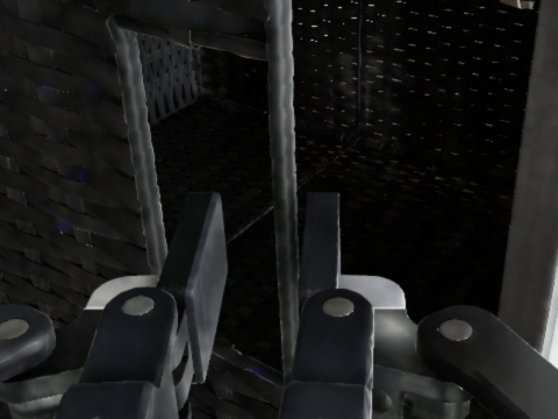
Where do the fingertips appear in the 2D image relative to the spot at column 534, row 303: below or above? above
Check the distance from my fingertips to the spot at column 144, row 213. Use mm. 36
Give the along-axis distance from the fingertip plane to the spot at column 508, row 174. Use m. 0.290
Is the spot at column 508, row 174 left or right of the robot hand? right
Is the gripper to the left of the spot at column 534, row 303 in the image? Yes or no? yes
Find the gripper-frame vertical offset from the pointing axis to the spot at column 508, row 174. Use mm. down 137
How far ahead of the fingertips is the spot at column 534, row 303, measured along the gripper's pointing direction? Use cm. 4.7
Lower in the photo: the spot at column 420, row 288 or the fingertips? the spot at column 420, row 288
